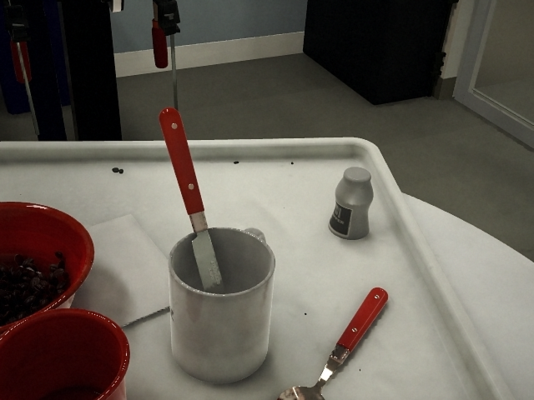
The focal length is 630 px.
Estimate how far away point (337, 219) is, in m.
0.656
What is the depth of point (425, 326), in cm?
56.0
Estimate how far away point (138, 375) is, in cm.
49.7
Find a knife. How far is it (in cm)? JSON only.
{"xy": [188, 191], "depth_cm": 49.1}
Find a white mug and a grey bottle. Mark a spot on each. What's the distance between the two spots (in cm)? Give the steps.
White mug: pixel (207, 342), depth ≈ 46.7 cm
Grey bottle: pixel (341, 221), depth ≈ 65.2 cm
Offset across the image ≈ 14.8 cm
Depth offset = 65.2 − 46.7 = 18.5 cm
Distance = √(offset across the image² + depth offset²) = √(14.8² + 18.5²) = 23.7 cm
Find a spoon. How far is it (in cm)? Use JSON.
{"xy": [375, 307], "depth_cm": 56.2}
